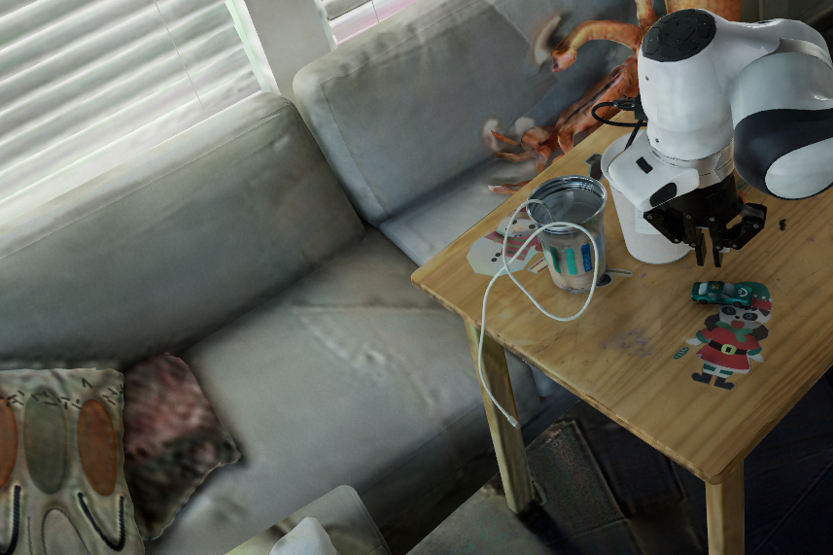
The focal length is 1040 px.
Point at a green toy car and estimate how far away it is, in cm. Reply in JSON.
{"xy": [743, 294], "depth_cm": 121.5}
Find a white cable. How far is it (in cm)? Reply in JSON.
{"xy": [565, 319], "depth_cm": 121.3}
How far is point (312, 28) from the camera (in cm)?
230.2
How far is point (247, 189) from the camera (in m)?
2.102
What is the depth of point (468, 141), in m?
2.308
